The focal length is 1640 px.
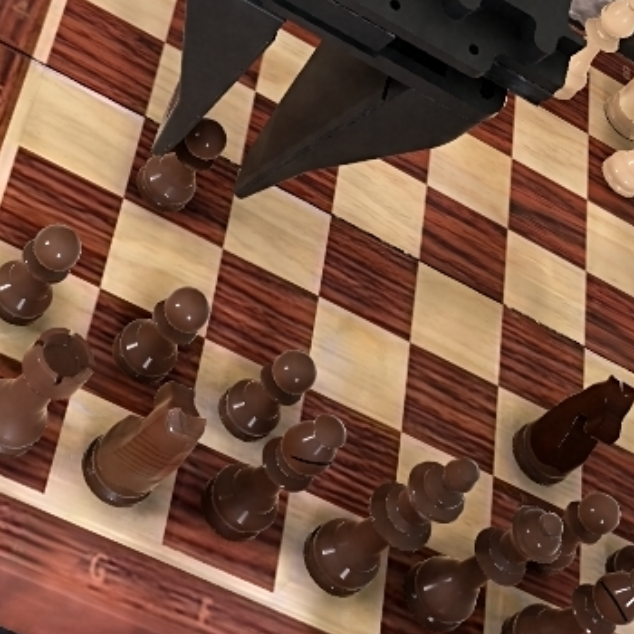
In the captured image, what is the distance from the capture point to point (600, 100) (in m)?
0.57

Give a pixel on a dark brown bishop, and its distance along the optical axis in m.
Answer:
[596, 614], 0.401 m

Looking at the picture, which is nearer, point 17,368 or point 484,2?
point 484,2

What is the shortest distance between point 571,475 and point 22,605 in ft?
0.56

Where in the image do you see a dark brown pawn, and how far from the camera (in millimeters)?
(201, 144), 411 millimeters

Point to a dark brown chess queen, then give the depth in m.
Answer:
[457,587], 0.403 m

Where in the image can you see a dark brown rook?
[11, 430]

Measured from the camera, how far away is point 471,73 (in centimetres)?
34.5

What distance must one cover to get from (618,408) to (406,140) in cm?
10.8

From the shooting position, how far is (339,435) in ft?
1.19

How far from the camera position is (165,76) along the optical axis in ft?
1.49

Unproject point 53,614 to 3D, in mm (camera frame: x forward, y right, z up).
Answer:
(366, -59, -66)

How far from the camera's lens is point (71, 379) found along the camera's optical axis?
343mm

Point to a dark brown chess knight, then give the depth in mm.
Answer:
(122, 477), 368 mm

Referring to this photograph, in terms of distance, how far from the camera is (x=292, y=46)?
49.1 cm

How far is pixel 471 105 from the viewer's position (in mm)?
355

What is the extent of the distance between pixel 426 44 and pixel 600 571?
17.7 centimetres

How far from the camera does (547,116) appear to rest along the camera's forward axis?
545 millimetres

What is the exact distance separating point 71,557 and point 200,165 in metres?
0.11

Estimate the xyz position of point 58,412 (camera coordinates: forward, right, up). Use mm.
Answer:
(380, -60, -22)
